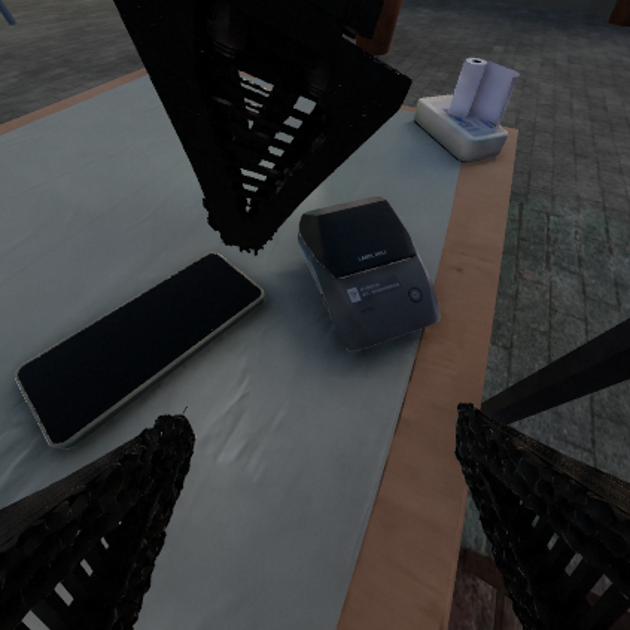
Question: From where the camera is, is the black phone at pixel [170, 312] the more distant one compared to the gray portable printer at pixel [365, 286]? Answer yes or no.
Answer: Yes

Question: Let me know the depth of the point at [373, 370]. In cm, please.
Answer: Roughly 20.3 cm

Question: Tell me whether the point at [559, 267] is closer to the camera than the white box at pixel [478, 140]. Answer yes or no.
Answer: No

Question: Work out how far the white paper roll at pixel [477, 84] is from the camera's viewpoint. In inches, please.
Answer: Roughly 14.0 in

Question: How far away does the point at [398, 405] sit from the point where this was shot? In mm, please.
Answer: Roughly 187 mm

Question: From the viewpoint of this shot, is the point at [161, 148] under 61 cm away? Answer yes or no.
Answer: Yes

